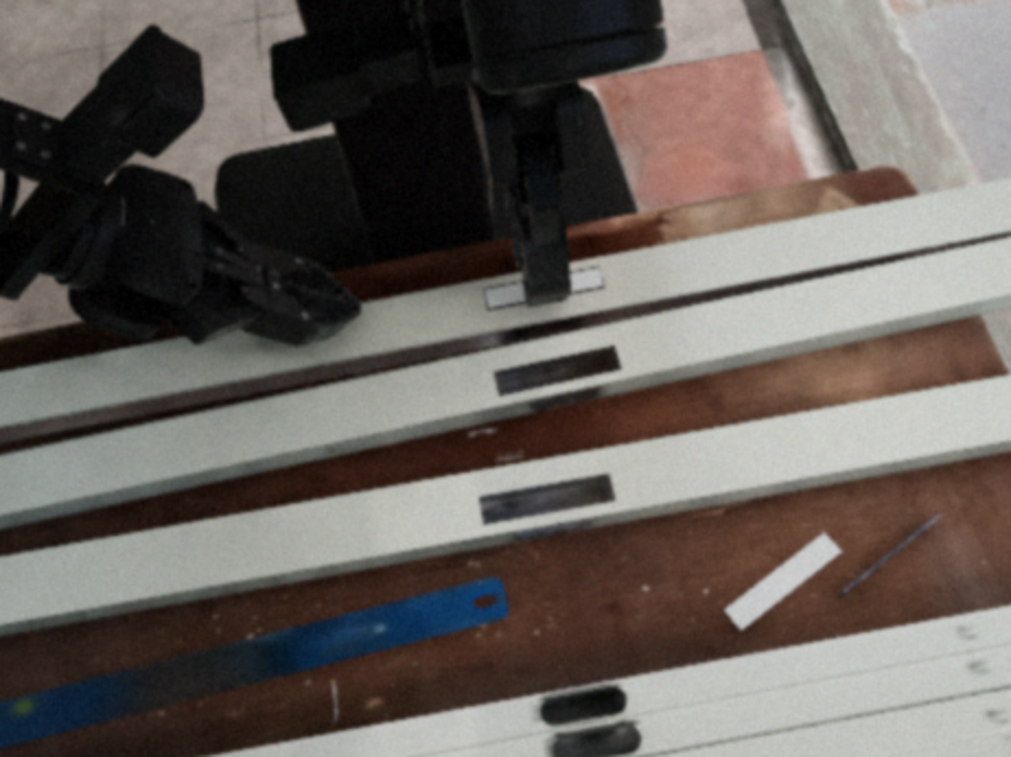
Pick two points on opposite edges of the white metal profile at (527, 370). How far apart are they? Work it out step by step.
Real size ≈ 4.4 cm
Edges: (521, 341), (536, 410)
Size in the image = √((536 − 521)² + (410 − 341)²) = 71 px
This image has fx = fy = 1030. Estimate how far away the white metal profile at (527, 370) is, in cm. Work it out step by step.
Distance = focal length × real size ÷ size in the image = 1030 × 4.4 ÷ 71 = 63.8 cm
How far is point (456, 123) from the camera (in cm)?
103.4
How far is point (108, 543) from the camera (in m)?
0.593
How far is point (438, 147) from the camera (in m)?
1.059
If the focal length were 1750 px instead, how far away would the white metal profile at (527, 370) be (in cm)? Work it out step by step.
Distance = focal length × real size ÷ size in the image = 1750 × 4.4 ÷ 71 = 108.5 cm
